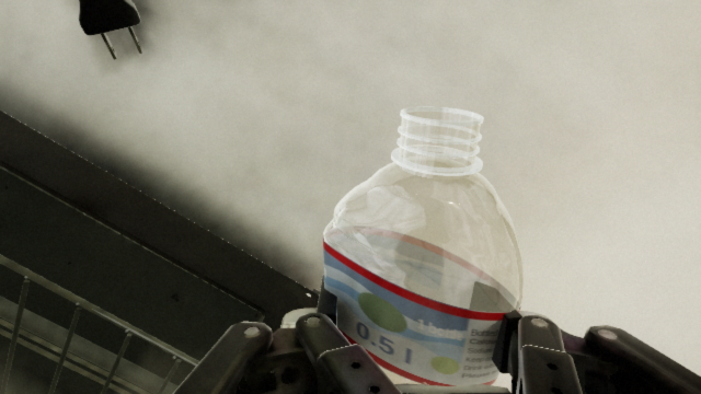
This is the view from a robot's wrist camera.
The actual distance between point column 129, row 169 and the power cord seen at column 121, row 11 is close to 3.8 inches.
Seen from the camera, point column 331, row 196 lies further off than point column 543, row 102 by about 1.5 inches.
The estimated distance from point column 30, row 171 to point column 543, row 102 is 10.0 inches.
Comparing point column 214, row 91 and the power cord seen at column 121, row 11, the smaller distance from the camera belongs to the power cord seen at column 121, row 11.
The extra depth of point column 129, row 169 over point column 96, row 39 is 1.3 inches.
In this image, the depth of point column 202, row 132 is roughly 8.1 inches.
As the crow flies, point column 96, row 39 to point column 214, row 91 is 2.6 inches.
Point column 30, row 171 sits 6.8 inches from the camera.
